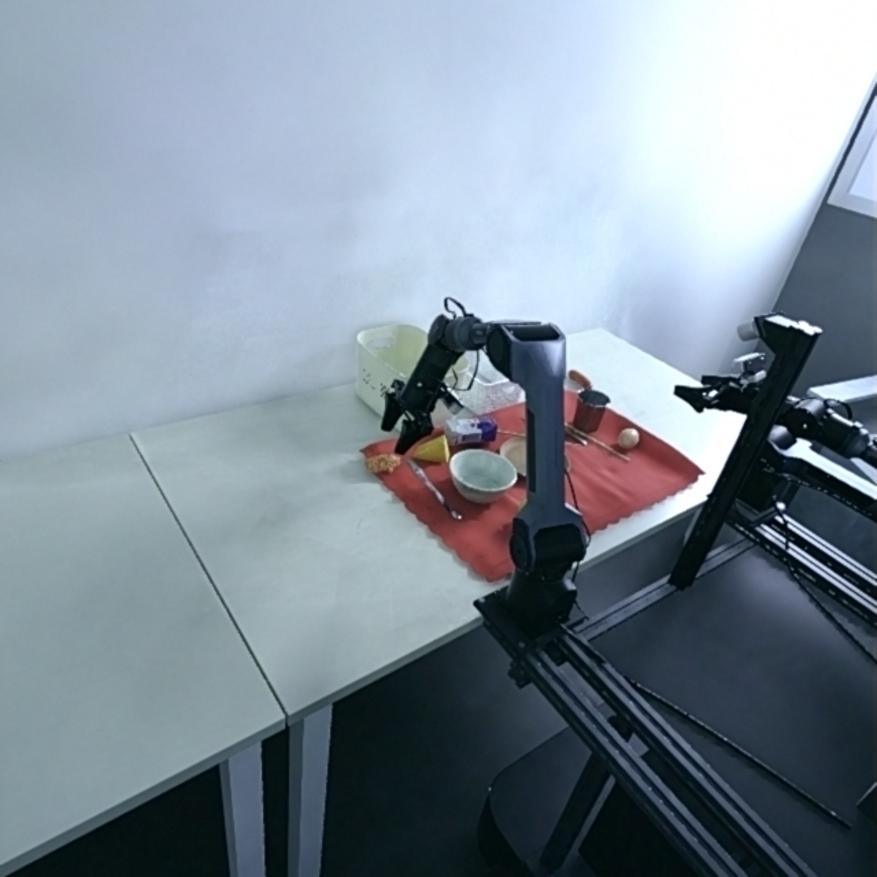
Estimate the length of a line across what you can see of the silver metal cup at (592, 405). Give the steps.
Physical span ≈ 10.2 cm
Edges: (588, 432), (595, 390)
Span in pixels = √((595 − 588)² + (432 − 390)²) = 43 px
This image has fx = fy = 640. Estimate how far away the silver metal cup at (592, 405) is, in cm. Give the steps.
Distance from the camera = focal length × physical span ÷ span in pixels = 640 × 10.2 ÷ 43 = 151.8 cm
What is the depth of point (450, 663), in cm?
180.1
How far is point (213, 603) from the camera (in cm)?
94.0
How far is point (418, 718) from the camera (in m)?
1.650
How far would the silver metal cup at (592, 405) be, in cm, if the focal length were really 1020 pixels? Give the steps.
Distance from the camera = focal length × physical span ÷ span in pixels = 1020 × 10.2 ÷ 43 = 242.0 cm
